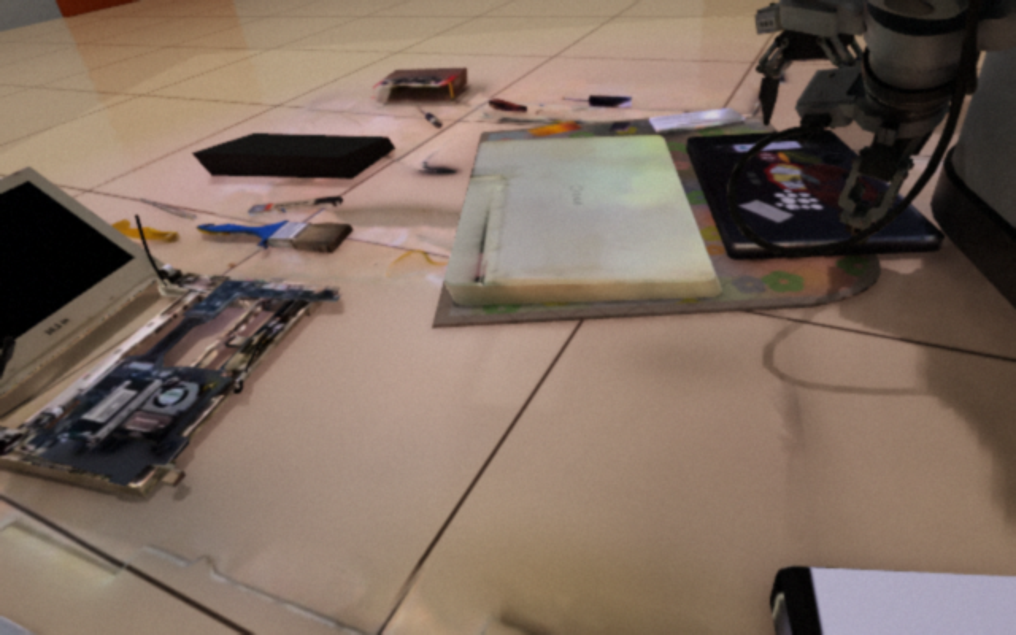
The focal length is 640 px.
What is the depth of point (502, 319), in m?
0.579
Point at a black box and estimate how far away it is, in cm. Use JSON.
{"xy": [318, 154], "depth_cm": 87.0}
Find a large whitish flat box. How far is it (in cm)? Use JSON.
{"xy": [551, 199], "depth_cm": 72.0}
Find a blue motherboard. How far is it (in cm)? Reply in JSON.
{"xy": [134, 427], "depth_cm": 48.3}
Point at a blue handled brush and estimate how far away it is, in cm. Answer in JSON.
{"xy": [313, 238], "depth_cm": 73.2}
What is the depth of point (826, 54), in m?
0.756
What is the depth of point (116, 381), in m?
0.540
